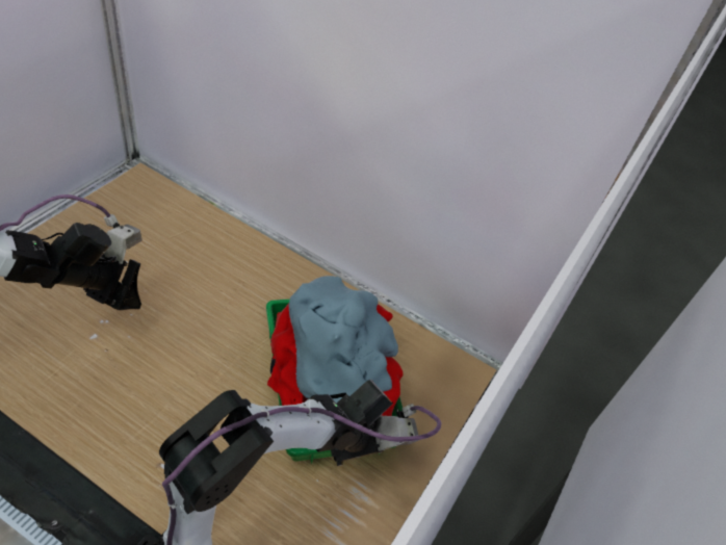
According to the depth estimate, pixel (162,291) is 1.5 m from the camera.
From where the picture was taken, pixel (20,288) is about 1.5 m away.
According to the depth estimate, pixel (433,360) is 1.5 m from the camera.
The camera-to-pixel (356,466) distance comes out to 1.3 m.
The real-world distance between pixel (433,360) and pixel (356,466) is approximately 0.3 m.
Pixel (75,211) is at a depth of 1.6 m.
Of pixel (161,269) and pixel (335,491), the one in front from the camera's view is pixel (335,491).
